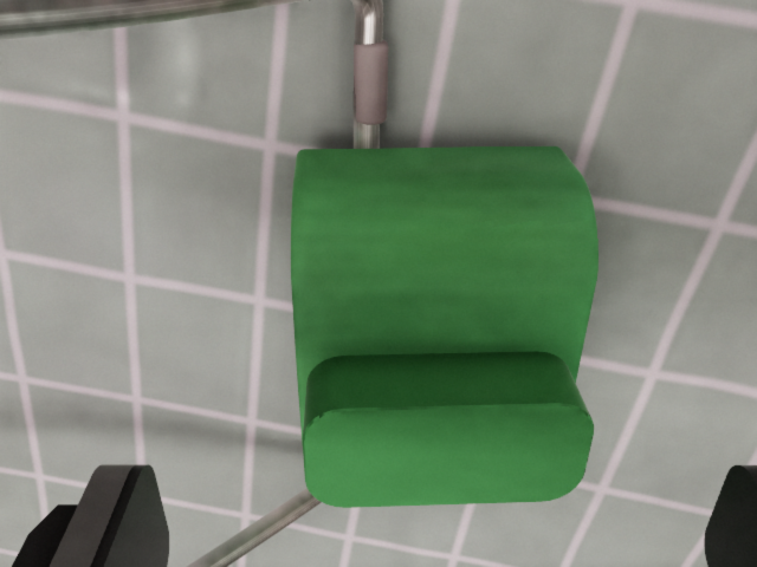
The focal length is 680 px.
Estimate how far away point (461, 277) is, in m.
0.14
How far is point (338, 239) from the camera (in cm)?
13.9
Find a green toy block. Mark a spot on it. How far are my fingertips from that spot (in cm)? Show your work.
Where the fingertips would meet: pixel (435, 474), depth ≈ 10.9 cm
Green toy block: pixel (392, 366), depth ≈ 14.5 cm
Forward = object depth - fingertip depth = 14.5 - 10.9 = 3.6 cm
Right of the fingertips ≈ -0.6 cm
Down from the fingertips ≈ -1.3 cm
Distance = sqrt(forward^2 + right^2 + down^2) = sqrt(3.6^2 + (-0.6)^2 + (-1.3)^2) = 3.9 cm
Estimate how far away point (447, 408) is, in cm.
13.4
